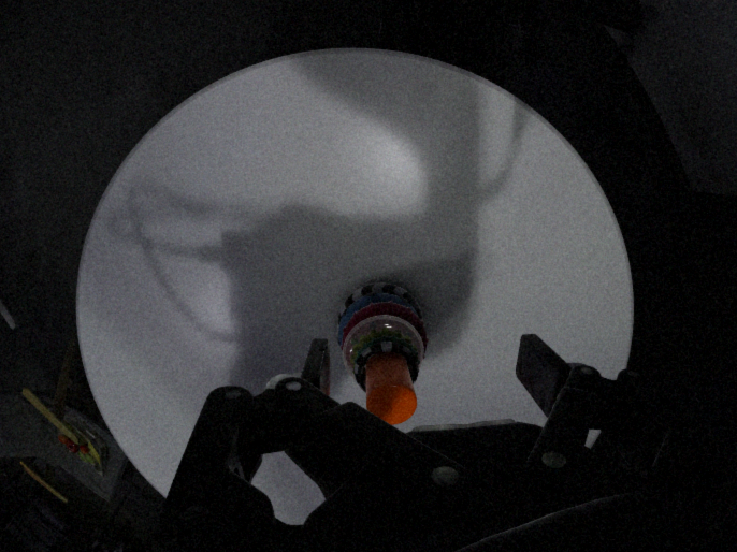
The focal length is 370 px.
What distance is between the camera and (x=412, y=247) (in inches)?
17.29

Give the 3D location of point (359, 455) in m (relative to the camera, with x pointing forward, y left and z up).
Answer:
(0.077, 0.002, -0.041)

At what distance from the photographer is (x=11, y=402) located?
101.1cm

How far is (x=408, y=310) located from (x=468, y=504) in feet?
1.044

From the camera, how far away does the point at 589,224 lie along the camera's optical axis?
0.436m

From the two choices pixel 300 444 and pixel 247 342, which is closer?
pixel 300 444

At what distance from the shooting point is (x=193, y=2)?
122.9 cm

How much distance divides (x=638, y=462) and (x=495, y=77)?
1.633 m

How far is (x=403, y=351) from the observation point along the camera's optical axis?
325mm

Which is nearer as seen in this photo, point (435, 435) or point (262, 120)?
point (435, 435)

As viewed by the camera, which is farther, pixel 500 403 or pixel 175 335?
pixel 500 403

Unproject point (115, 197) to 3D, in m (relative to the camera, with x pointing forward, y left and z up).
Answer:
(0.412, 0.346, 0.108)

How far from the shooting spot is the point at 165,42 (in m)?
1.271

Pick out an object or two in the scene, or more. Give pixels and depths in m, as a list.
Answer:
- clear ring [379, 324]: 0.354 m
- orange stand [392, 382]: 0.273 m

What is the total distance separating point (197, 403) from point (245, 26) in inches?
60.09

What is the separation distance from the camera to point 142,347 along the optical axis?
46.5cm

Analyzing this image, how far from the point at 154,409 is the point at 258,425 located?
52.5cm

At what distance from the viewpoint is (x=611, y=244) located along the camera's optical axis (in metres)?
0.443
